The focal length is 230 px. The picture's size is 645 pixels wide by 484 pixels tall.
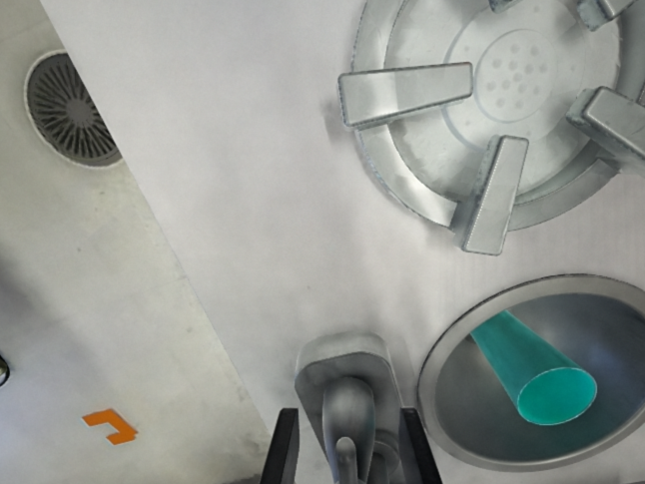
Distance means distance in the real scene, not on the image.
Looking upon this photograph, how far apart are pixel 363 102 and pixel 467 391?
248 millimetres

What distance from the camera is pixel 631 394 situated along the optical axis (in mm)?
148

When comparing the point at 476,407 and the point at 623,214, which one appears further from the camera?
the point at 476,407

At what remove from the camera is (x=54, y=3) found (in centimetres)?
9.8

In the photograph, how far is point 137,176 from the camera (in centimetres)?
12.0

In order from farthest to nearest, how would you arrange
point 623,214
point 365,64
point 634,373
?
point 634,373 → point 623,214 → point 365,64

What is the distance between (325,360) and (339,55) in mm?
150

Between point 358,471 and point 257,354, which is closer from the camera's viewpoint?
point 358,471

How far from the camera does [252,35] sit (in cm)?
9.4

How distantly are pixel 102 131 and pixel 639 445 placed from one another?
0.923 meters

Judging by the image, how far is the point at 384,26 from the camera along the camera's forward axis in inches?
3.10

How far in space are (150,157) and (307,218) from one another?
8.0 cm

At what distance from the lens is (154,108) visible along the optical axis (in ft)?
0.355

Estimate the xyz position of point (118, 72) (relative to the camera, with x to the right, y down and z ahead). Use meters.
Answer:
(-0.088, -0.076, 0.104)

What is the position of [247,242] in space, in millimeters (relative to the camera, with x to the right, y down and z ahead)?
(-39, 0, 128)

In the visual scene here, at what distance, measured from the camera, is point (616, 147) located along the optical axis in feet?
0.249

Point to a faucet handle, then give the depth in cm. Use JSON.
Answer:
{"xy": [352, 458], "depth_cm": 8.5}

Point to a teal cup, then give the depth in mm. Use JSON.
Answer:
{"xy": [562, 391], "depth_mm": 153}

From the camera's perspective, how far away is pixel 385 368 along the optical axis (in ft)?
0.426
